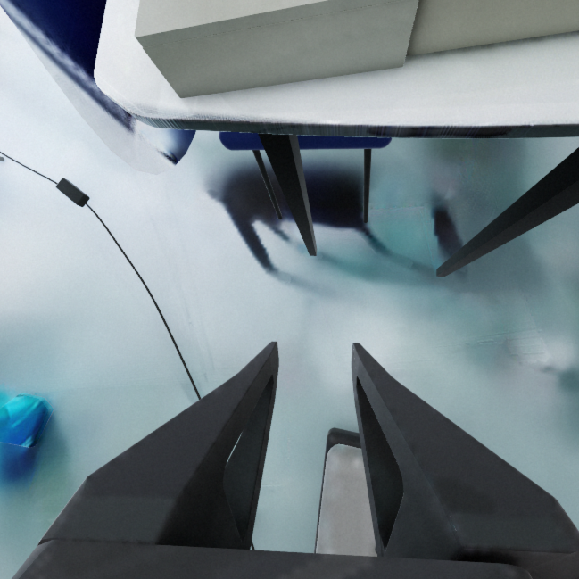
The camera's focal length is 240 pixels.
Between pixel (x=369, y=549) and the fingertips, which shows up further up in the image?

The fingertips

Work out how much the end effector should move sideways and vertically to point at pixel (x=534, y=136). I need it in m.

Right: 0.145 metres / up: 0.098 metres

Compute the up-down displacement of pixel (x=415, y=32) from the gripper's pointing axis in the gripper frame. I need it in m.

Up: 0.159 metres

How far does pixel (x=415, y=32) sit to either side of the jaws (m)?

Right: 0.062 metres

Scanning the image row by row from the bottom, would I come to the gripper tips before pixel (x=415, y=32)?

Yes

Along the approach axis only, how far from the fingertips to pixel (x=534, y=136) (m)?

About 0.104 metres

